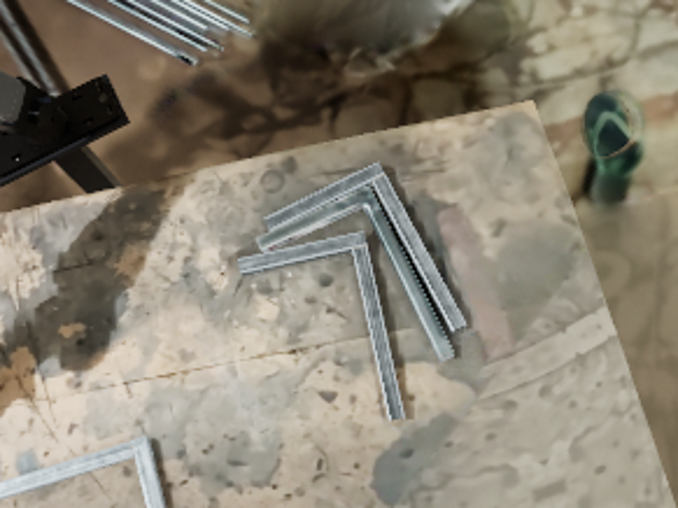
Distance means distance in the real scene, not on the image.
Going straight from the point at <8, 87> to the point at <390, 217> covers 0.50 meters.
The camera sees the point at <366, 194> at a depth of 1.24 meters.
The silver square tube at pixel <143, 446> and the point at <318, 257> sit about 0.33 meters from each other.
